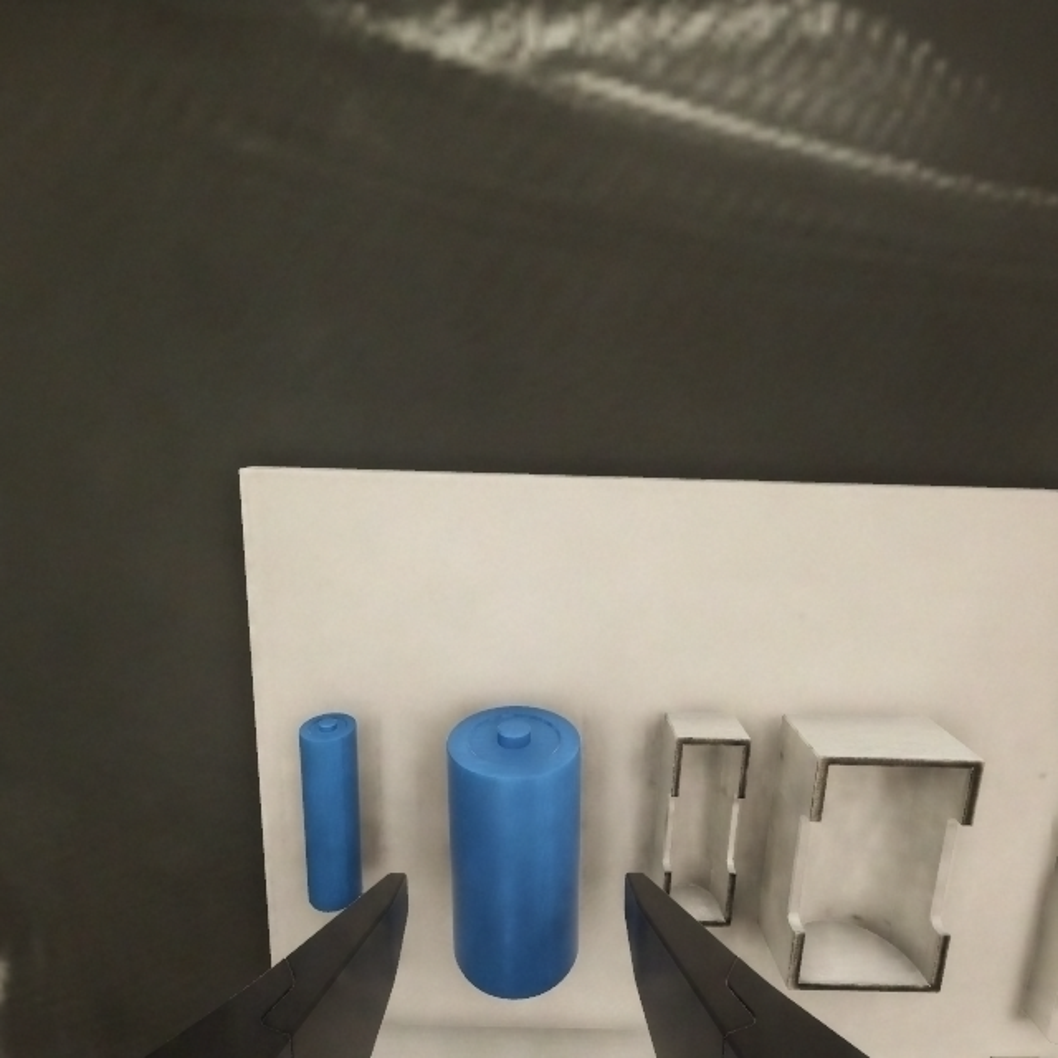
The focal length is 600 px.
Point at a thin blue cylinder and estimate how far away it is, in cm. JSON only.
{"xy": [336, 782], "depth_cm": 15.0}
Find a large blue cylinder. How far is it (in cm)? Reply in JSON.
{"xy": [526, 830], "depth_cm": 13.1}
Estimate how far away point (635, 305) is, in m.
0.146
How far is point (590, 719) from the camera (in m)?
0.161
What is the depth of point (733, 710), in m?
0.161
